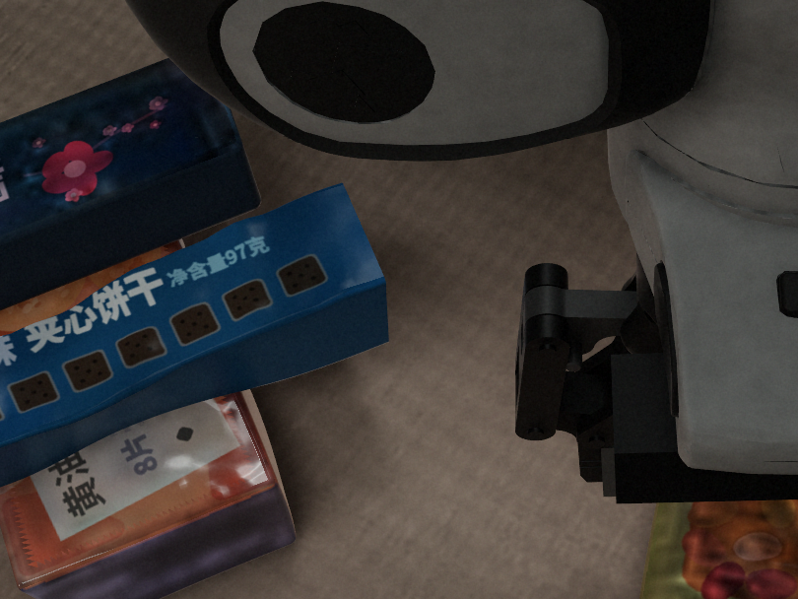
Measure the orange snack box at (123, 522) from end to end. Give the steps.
True size: about 9.6 cm
Edges: (13, 570), (274, 457)
Apparent size = sqrt((274 - 13)^2 + (570 - 457)^2) = 284 px
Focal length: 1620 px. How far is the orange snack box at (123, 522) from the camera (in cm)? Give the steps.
Distance = focal length * true size / apparent size = 1620 * 9.6 / 284 = 54.8 cm
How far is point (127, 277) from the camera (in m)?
0.56
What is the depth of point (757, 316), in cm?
32.9
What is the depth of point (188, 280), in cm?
55.2
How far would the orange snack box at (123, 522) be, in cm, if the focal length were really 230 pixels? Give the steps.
Distance = focal length * true size / apparent size = 230 * 9.6 / 284 = 7.8 cm
